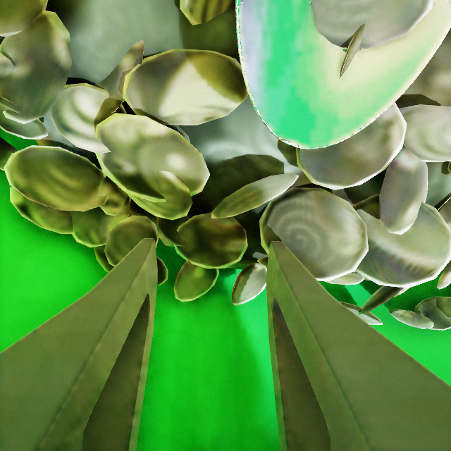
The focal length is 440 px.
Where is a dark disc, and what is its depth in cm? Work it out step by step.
Position in the image: (213, 235)
Edge pixels: (179, 234), (247, 248)
Size in the image = √((247 - 179)² + (248 - 234)²) = 69 px
Physical size ≈ 2.0 cm
Distance = focal length × physical size / size in the image = 440 × 2.0 / 69 = 12.8 cm
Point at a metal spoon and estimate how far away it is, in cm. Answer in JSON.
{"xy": [305, 58], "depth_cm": 7.4}
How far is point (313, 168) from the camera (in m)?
0.10
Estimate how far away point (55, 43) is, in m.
0.09
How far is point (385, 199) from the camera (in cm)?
10.0
